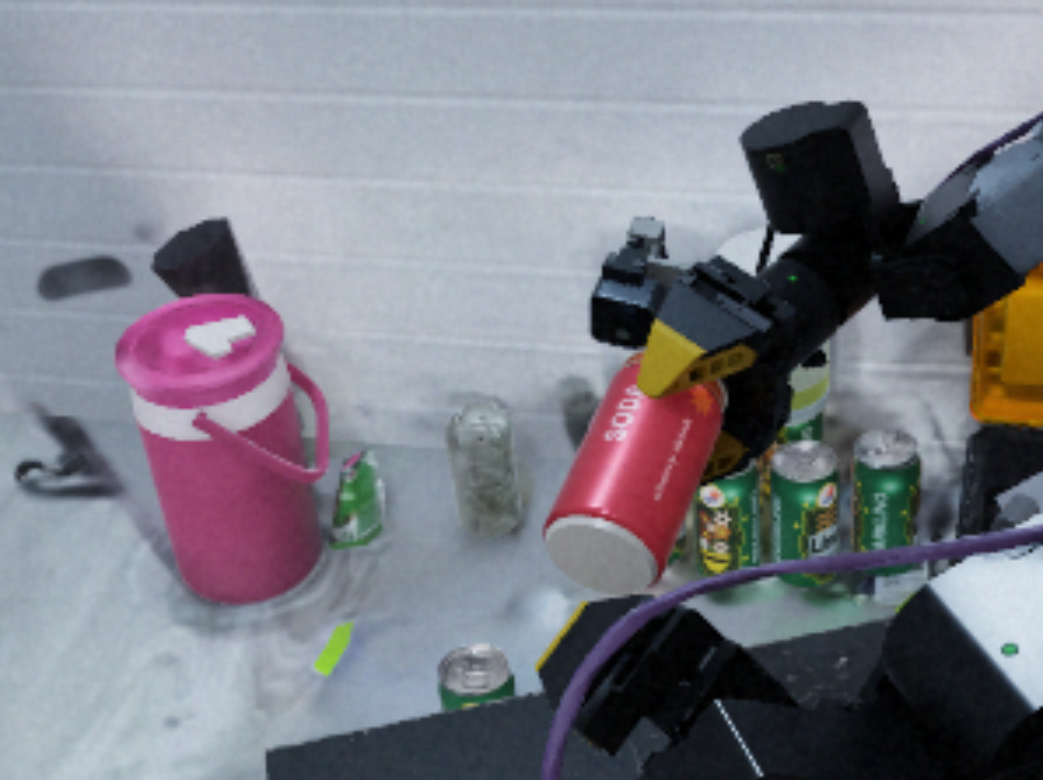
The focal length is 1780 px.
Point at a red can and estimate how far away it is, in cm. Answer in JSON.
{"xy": [656, 459], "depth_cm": 94.4}
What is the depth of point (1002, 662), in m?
0.569
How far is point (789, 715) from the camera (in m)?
0.585
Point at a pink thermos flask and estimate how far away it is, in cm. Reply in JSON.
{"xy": [211, 477], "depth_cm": 147.6}
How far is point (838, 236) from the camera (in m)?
1.054
